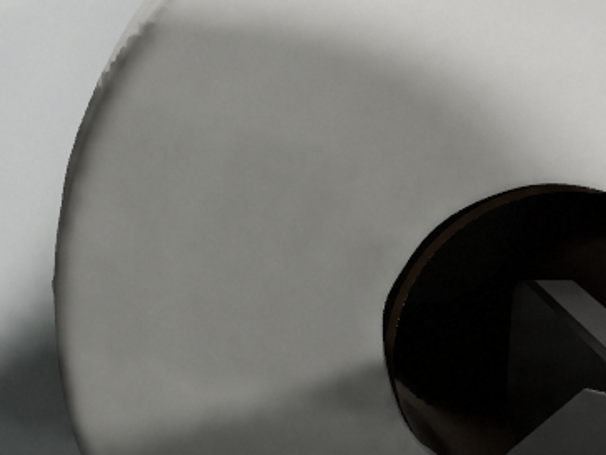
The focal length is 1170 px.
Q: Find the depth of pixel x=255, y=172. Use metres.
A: around 0.146 metres
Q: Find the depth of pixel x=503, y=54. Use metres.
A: around 0.146 metres
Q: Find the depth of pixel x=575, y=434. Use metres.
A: around 0.093 metres
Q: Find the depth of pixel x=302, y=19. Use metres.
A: around 0.142 metres
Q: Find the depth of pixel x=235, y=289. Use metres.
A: around 0.149 metres
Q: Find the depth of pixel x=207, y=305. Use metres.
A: around 0.150 metres
